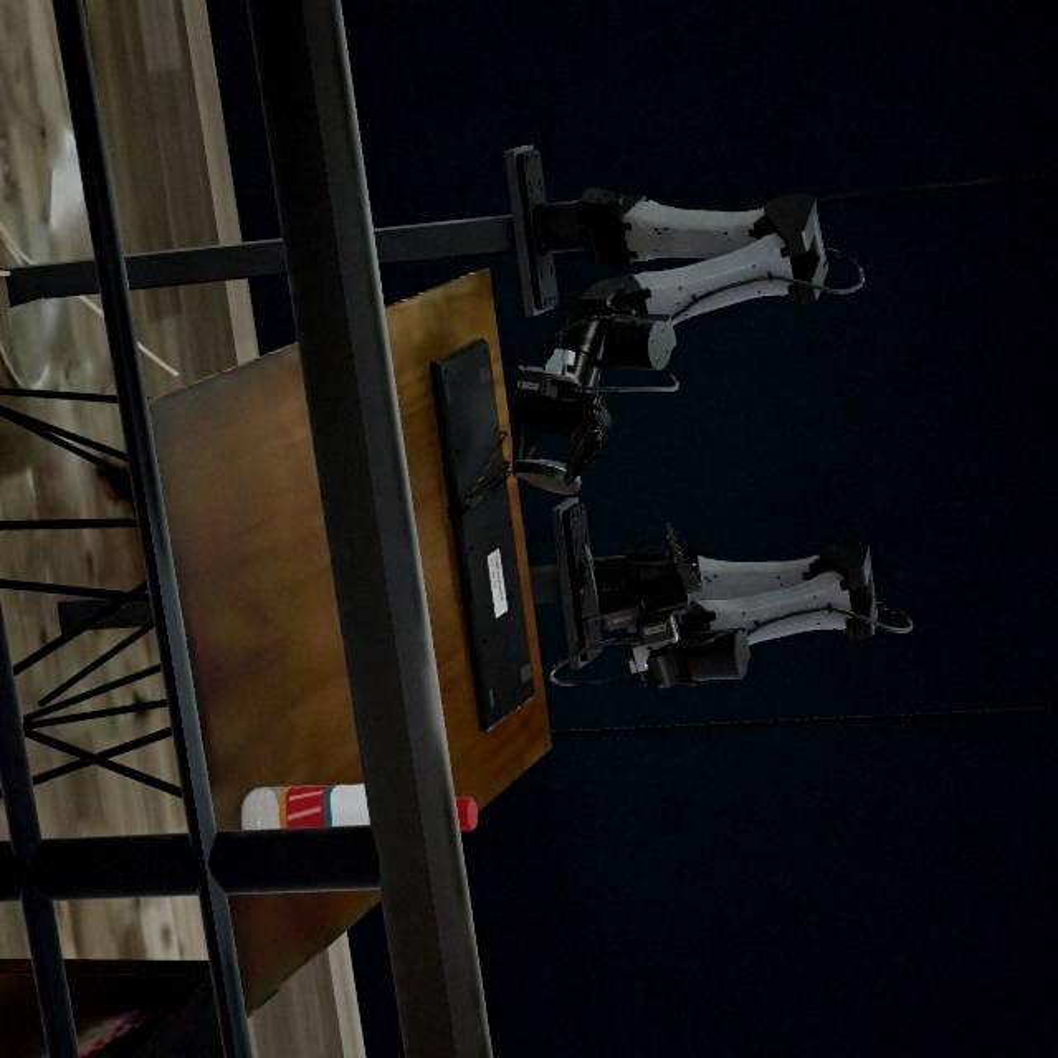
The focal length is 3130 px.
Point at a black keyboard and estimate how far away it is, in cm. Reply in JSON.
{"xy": [476, 500], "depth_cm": 361.9}
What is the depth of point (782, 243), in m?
3.677
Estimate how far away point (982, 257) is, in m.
4.576
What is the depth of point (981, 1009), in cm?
483.5
